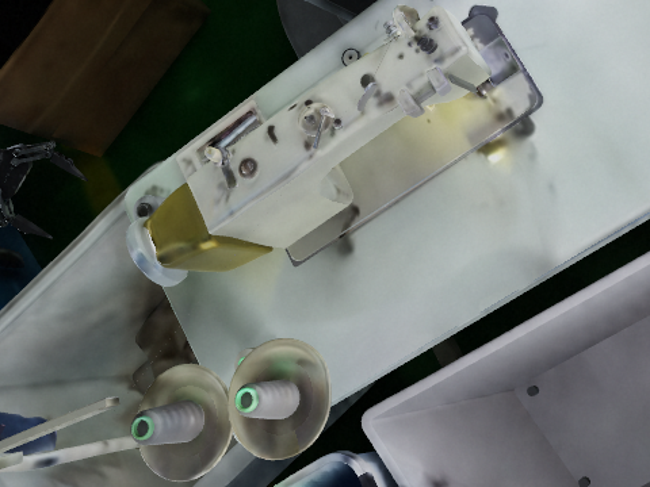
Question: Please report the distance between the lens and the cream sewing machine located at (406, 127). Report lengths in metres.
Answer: 1.45

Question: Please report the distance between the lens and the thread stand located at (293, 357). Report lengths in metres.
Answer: 1.18

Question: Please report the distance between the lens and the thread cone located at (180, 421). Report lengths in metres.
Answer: 1.17

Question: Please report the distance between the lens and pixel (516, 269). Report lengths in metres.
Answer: 1.36

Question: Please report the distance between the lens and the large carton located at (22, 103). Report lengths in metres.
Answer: 2.29

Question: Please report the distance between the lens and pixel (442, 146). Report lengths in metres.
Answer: 1.42

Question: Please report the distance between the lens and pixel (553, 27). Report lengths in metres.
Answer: 1.35

